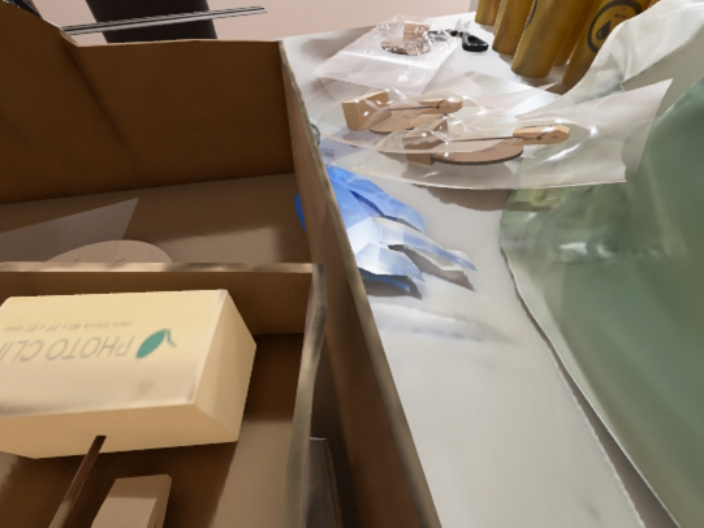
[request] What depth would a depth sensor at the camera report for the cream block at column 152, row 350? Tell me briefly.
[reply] That's 6.1 cm.
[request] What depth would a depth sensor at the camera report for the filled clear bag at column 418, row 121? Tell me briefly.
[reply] That's 21.1 cm.
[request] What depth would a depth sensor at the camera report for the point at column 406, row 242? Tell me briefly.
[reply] That's 19.1 cm.
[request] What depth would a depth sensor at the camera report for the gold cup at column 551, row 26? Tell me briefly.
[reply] That's 34.6 cm.
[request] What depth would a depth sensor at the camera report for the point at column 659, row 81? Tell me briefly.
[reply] That's 19.0 cm.
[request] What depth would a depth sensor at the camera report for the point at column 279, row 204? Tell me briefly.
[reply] That's 22.7 cm.
